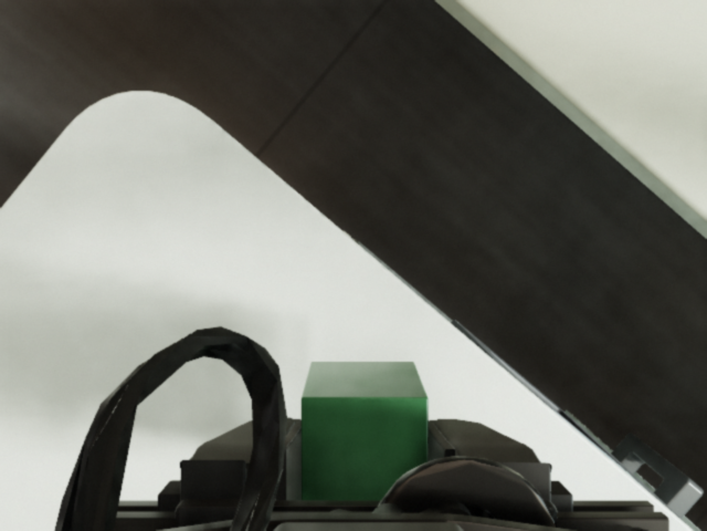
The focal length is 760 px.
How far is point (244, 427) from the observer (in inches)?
6.16

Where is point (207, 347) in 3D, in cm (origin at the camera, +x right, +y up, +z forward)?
(-1.5, -0.9, 8.1)

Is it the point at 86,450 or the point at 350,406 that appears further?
the point at 350,406

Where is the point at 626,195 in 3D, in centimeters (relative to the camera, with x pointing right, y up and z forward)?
(27.9, 7.2, 78.2)

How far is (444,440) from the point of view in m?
0.14

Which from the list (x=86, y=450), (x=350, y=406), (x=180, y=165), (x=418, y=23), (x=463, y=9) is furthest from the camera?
(x=418, y=23)

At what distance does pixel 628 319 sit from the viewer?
79.2 cm

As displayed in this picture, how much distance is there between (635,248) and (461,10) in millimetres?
515

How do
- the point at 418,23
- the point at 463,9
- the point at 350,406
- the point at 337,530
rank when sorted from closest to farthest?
the point at 337,530 → the point at 350,406 → the point at 463,9 → the point at 418,23

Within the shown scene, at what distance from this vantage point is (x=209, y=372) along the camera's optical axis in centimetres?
22.9

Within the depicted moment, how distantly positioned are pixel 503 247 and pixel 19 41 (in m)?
0.53

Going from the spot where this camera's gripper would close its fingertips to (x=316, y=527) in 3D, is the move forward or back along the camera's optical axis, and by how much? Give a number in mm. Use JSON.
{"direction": "back", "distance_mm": 68}

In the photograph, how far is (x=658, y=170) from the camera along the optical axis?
13.49 inches

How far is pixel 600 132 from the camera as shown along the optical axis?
0.35 metres

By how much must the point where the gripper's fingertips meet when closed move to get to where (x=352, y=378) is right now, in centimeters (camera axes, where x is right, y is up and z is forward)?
(-0.2, 1.9, 0.2)

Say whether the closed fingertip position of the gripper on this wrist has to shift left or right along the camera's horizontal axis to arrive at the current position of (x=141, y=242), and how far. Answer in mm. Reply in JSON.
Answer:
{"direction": "left", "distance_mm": 65}

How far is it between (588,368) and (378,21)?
1.361ft

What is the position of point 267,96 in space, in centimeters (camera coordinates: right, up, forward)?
(-8.6, 16.9, 76.8)

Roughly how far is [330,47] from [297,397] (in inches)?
23.40

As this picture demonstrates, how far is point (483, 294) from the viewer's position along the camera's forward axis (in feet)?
2.58

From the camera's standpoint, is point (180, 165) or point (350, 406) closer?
point (350, 406)

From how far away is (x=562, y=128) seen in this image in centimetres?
77.6

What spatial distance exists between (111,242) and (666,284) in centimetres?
68.9

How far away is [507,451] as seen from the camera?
13.2 cm

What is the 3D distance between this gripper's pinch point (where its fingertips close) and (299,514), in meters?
0.06

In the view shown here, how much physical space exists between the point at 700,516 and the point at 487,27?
0.68 m

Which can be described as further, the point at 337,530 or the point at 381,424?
the point at 381,424
